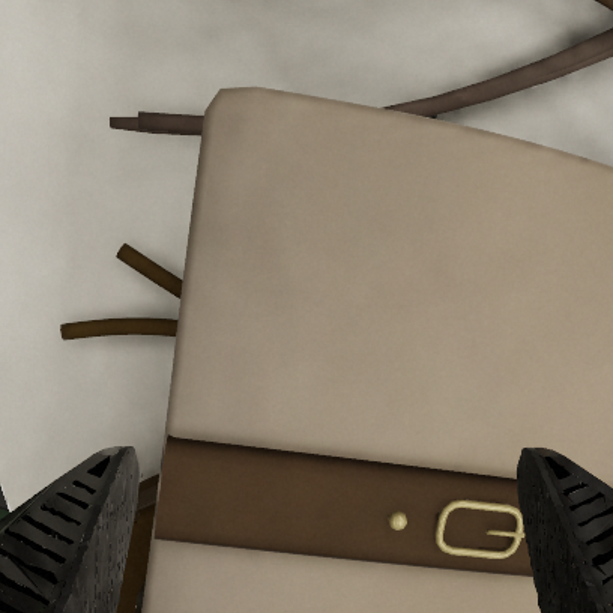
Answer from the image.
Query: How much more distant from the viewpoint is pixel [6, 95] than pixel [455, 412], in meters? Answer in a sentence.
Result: Behind pixel [455, 412], at a greater camera distance, sits pixel [6, 95], by 0.074 m.
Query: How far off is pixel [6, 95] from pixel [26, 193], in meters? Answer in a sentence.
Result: A straight line from pixel [26, 193] to pixel [6, 95] would be 0.037 m long.
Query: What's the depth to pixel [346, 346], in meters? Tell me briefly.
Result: The picture puts pixel [346, 346] at a depth of 0.208 m.
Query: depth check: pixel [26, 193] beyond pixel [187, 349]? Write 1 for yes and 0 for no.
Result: 1
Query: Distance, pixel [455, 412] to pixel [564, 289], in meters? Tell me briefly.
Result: The distance separating pixel [455, 412] and pixel [564, 289] is roughly 0.048 m.
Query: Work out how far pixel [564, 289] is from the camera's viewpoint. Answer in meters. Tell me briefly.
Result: The distance from the camera to pixel [564, 289] is 0.210 m.
